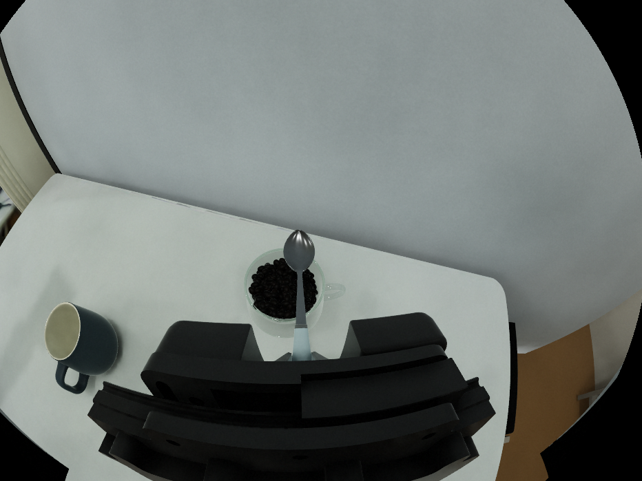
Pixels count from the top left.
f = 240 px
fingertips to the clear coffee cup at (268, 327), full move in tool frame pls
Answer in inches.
1.3 in to the left, then 2.6 in down, then 3.9 in forward
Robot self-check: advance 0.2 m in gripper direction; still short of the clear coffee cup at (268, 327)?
No
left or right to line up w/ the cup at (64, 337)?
Left
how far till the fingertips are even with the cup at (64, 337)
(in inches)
1.7 in
